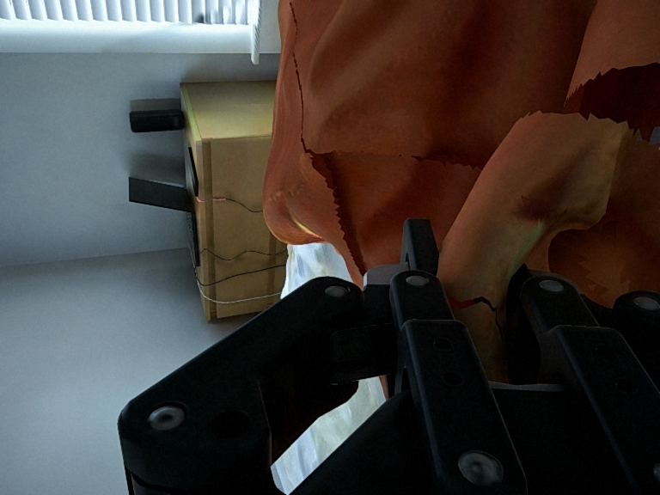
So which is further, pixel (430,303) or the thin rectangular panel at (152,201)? I think the thin rectangular panel at (152,201).
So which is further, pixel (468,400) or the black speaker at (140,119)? I think the black speaker at (140,119).
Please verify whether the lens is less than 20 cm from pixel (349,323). Yes.
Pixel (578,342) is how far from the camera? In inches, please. That's 3.8 in.
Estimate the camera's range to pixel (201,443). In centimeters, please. 7.9 cm or so.
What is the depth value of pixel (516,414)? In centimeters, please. About 9.0 cm from the camera.
